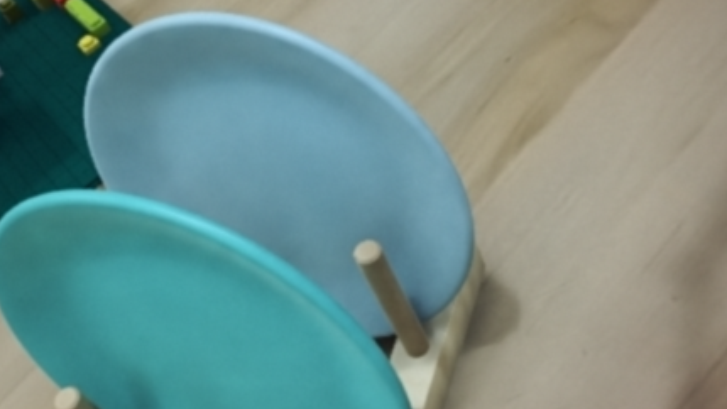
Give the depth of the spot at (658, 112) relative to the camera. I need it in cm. 32.2
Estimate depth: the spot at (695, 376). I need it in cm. 26.4
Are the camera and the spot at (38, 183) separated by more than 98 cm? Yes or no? No
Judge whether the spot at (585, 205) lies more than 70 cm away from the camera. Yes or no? No
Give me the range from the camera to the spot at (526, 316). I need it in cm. 29.1
